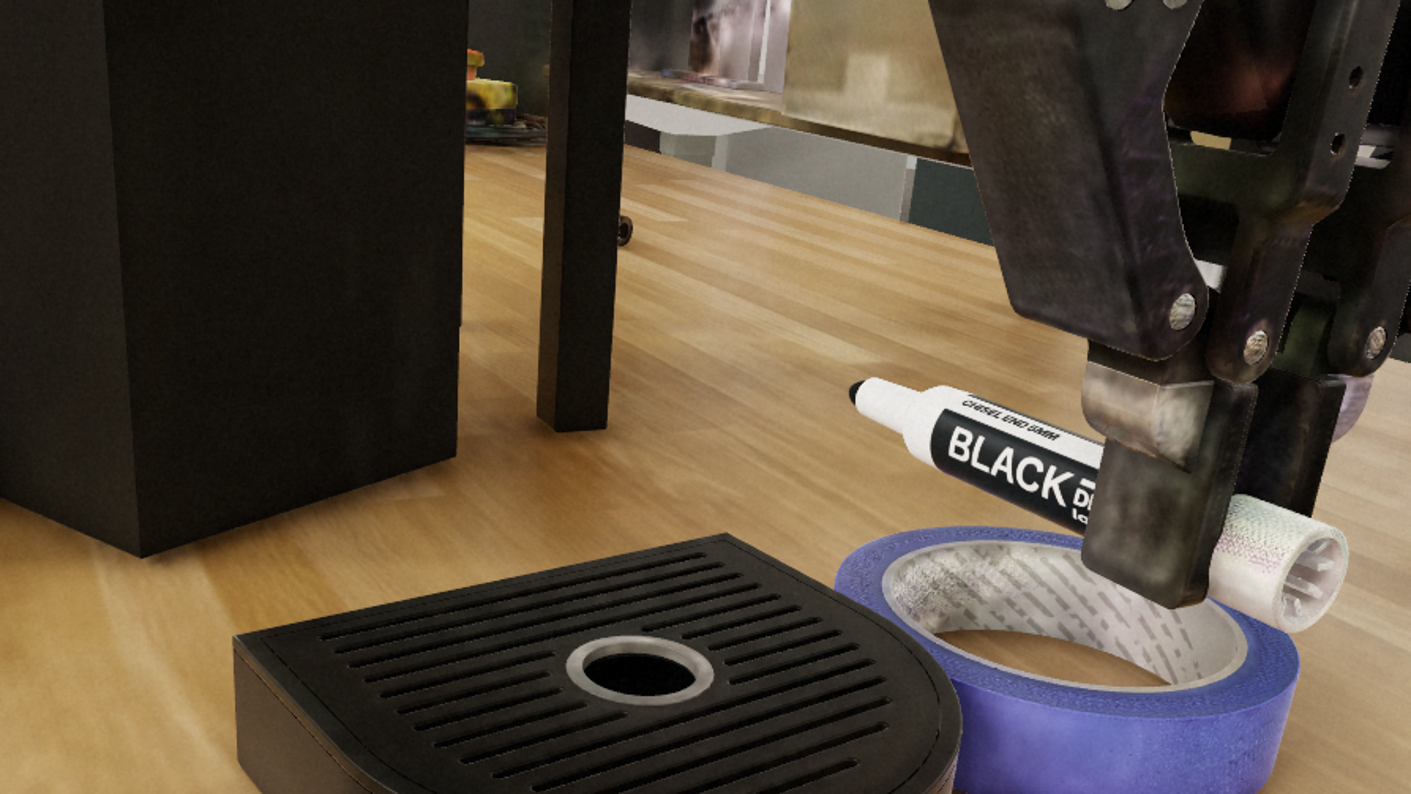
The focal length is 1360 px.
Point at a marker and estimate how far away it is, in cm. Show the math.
Position in the image: (963, 450)
Opposite edges: (958, 479), (994, 401)
Size in pixels = sqrt((994 - 958)^2 + (479 - 401)^2) = 86 px
True size ≈ 1.7 cm
Distance = focal length * true size / size in pixels = 1360 * 1.7 / 86 = 26.9 cm
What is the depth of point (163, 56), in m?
0.320
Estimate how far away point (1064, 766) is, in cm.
27.1
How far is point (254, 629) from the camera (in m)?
0.328
